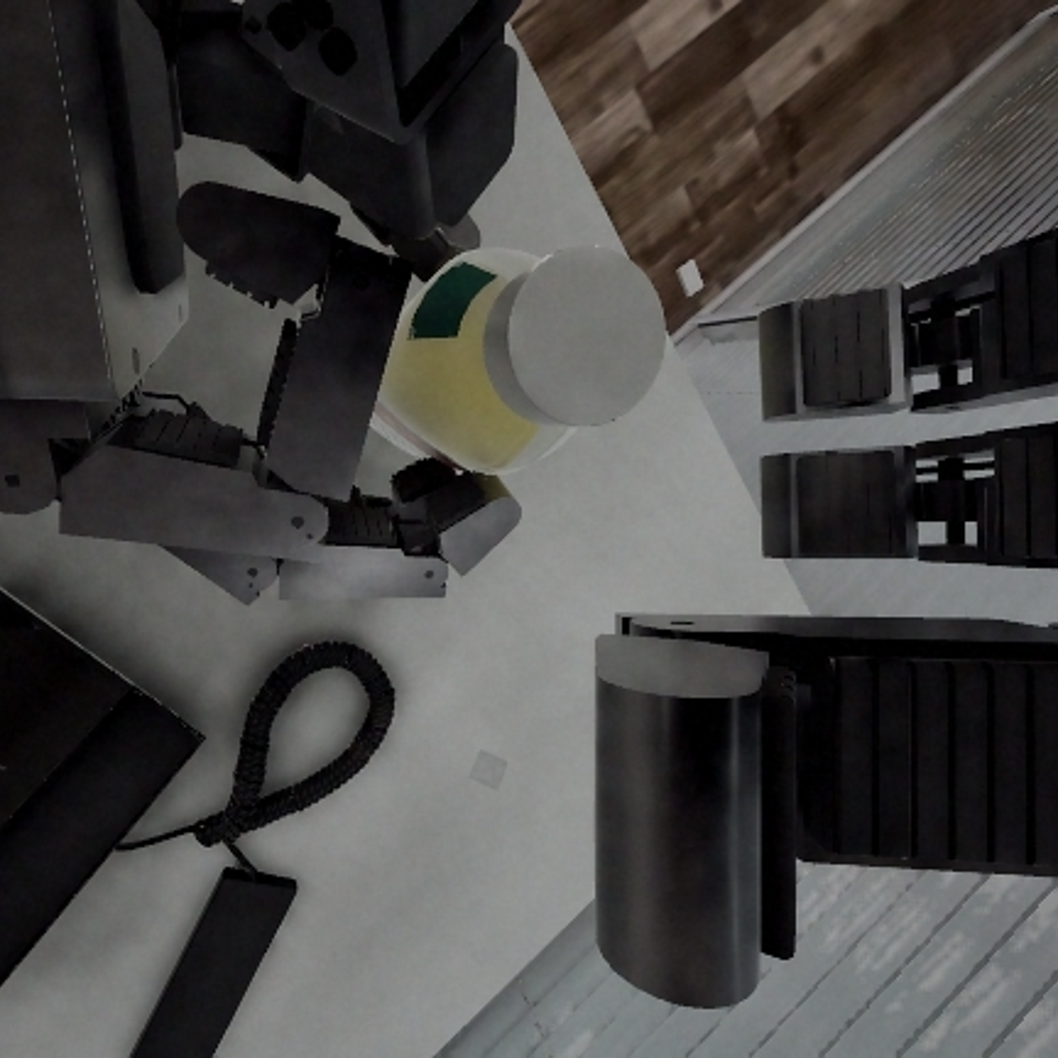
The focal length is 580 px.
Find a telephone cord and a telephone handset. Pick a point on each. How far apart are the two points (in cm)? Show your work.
Telephone cord: at (366, 667), depth ≈ 32.5 cm
Telephone handset: at (211, 1000), depth ≈ 34.6 cm
Difference across the image ≈ 22.4 cm
Depth difference = 34.6 - 32.5 = 2.1 cm
Total distance = √(difference across the image² + depth difference²) = √(22.4² + 2.1²) = 22.5 cm
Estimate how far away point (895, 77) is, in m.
1.26
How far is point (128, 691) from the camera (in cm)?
28.2
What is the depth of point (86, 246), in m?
0.09
